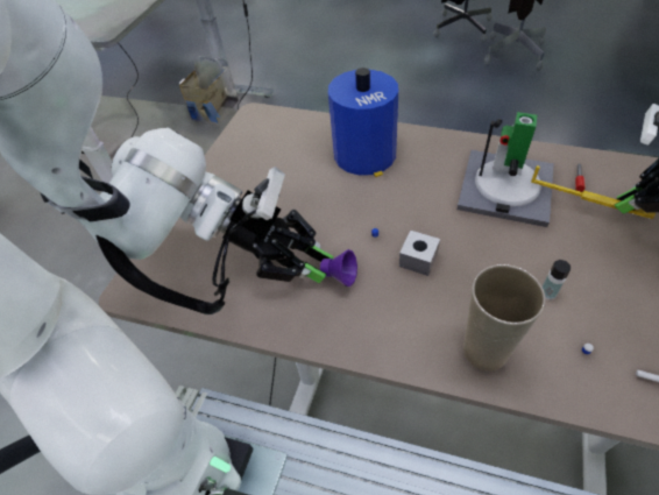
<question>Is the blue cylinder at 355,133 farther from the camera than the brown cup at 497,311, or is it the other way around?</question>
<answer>blue cylinder</answer>
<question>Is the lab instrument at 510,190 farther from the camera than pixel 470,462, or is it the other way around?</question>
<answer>lab instrument at 510,190</answer>
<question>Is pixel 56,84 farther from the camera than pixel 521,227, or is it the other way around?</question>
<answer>pixel 521,227</answer>
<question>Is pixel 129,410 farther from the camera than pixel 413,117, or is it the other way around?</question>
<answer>pixel 413,117</answer>
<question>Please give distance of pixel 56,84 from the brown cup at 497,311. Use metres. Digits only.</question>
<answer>0.587</answer>
